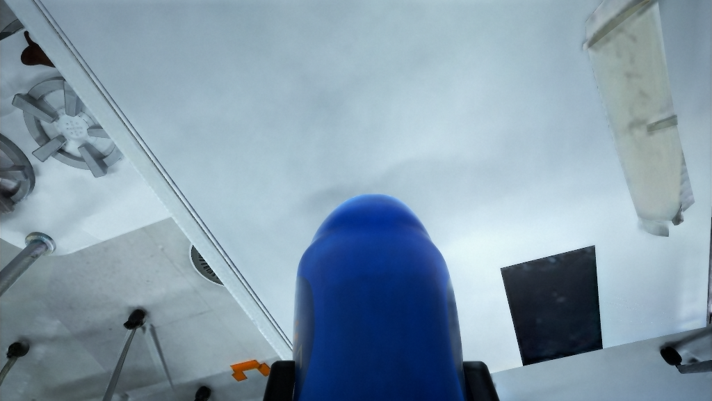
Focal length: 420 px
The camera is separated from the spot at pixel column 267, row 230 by 0.21 m.
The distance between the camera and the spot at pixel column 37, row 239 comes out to 0.68 m.
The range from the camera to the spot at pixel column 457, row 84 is 0.17 m.
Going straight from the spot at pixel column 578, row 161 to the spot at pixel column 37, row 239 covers 0.79 m.
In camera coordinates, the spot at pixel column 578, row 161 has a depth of 0.19 m.
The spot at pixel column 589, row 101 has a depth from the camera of 0.18 m.
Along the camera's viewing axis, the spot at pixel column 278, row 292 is 0.23 m out.
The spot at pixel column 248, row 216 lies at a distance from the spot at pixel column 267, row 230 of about 0.01 m.
